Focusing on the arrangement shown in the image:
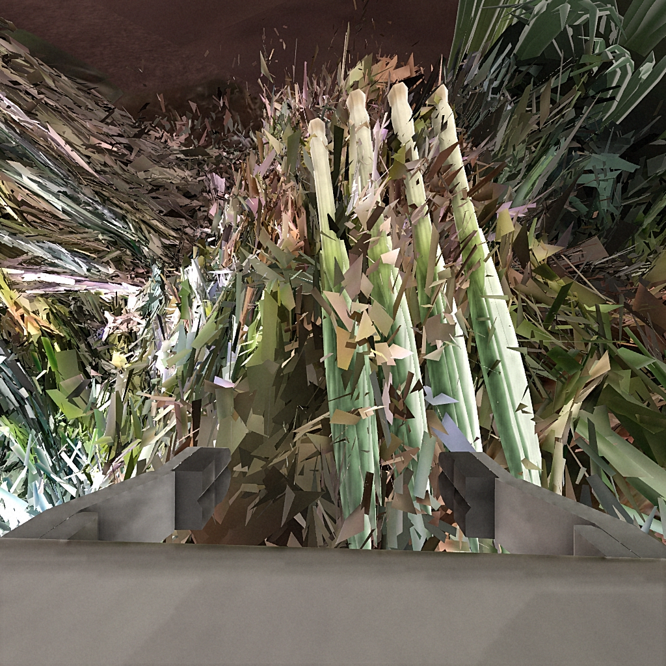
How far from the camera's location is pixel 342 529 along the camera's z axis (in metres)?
0.16

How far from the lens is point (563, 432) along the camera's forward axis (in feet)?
0.68

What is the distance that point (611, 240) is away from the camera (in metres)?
0.28

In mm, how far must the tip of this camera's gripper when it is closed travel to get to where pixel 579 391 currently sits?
252

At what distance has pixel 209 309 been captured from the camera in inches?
15.14

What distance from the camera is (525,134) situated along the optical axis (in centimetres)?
28.5

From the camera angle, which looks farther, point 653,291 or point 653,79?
point 653,79

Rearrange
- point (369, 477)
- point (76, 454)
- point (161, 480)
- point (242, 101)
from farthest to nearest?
1. point (242, 101)
2. point (76, 454)
3. point (369, 477)
4. point (161, 480)

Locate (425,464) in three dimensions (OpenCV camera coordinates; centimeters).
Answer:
(8.7, 12.3, 20.6)

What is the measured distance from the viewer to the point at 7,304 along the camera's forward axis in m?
0.41

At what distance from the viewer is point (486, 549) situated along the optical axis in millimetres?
245

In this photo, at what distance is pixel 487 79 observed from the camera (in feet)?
1.12

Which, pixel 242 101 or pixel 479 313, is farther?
pixel 242 101

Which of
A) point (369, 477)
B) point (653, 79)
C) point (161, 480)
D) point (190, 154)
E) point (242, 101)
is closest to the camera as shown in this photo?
point (161, 480)

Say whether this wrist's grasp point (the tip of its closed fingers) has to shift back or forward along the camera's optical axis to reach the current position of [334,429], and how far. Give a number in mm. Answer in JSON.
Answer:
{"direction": "forward", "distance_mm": 109}

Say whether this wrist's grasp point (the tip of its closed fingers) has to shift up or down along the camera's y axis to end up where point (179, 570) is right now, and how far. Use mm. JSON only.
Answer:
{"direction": "up", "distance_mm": 18}

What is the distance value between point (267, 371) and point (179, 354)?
114mm

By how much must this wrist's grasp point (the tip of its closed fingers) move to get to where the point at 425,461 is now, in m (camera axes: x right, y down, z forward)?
(0.087, 0.071, 0.124)

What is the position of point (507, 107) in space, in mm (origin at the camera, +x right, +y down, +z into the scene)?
(255, -330, 320)

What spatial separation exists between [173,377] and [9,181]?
60.3 cm

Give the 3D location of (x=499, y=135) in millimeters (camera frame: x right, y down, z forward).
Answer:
(220, -260, 288)

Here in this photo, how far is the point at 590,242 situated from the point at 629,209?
0.245 ft

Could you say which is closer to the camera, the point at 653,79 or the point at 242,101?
the point at 653,79

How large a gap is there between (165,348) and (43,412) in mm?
329

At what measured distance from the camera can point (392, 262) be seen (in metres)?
0.24

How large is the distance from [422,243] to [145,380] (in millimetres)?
509

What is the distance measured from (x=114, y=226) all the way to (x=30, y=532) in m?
0.74
